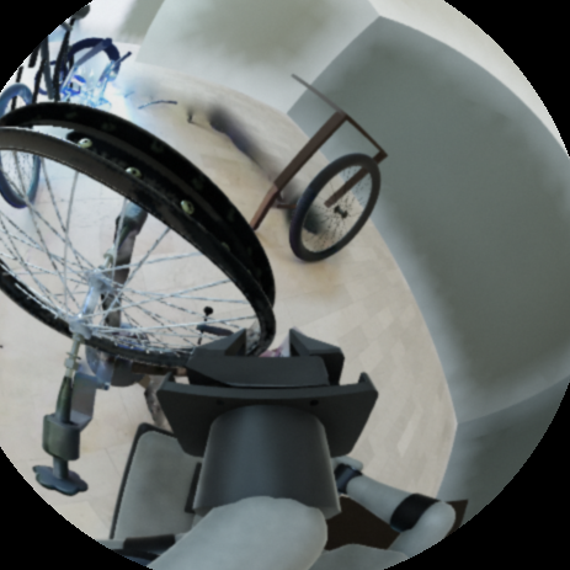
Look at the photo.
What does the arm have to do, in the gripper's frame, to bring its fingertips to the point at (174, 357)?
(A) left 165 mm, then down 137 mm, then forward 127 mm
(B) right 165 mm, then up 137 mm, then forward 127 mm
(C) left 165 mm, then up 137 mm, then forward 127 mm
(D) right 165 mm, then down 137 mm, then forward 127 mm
(A) left 165 mm, then down 137 mm, then forward 127 mm
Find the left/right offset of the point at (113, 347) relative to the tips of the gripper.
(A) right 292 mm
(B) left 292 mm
(B) left 292 mm
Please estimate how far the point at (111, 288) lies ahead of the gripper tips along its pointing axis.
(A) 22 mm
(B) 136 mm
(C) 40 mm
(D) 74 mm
(C) 40 mm
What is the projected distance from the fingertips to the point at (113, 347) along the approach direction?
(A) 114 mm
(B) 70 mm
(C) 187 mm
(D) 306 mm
(A) 114 mm
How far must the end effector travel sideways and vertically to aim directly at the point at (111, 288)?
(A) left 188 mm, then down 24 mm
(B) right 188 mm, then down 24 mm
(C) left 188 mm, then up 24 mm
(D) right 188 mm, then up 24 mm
(C) left 188 mm, then up 24 mm
